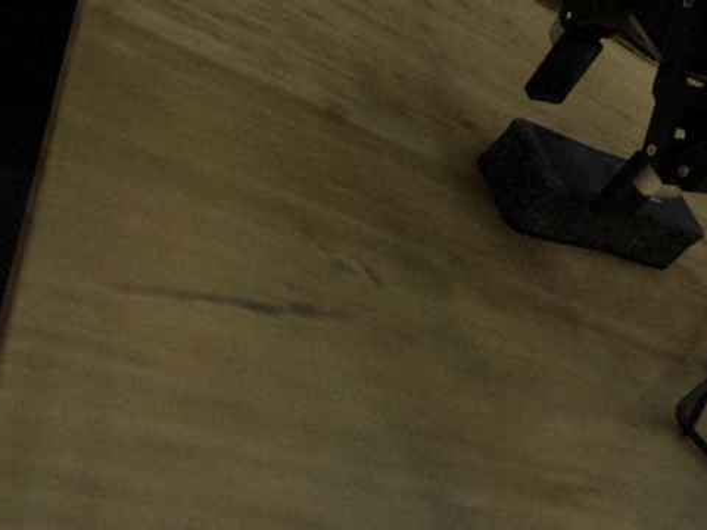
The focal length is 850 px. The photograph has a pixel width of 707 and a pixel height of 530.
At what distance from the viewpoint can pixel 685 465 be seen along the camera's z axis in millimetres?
352

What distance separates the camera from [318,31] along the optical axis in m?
0.411

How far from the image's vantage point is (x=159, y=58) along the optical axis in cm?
32.8

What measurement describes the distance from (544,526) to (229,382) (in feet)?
0.387

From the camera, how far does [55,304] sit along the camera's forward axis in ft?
0.766

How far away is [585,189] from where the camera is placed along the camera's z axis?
0.394 metres

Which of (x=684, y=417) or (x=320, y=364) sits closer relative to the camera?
(x=320, y=364)

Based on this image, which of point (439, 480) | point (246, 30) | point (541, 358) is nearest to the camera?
point (439, 480)

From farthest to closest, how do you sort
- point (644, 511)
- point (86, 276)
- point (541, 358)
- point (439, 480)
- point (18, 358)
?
point (541, 358), point (644, 511), point (439, 480), point (86, 276), point (18, 358)

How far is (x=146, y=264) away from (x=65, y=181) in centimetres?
3.5

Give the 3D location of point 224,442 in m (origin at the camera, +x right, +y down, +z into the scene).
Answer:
(-0.035, 0.048, 0.235)

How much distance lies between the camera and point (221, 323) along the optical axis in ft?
0.857

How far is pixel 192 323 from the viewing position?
25.5 centimetres

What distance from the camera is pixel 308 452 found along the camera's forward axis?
248mm

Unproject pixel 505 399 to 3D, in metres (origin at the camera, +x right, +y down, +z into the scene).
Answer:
(0.056, 0.050, 0.313)

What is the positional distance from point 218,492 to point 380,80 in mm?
247

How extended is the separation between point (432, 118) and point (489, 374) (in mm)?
154

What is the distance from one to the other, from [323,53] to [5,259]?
0.897m

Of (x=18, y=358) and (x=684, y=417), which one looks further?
(x=684, y=417)

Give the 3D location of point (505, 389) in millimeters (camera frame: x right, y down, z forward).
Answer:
(57, 47, 317)

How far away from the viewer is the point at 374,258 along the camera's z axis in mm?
323

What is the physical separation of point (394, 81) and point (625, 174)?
0.129 m
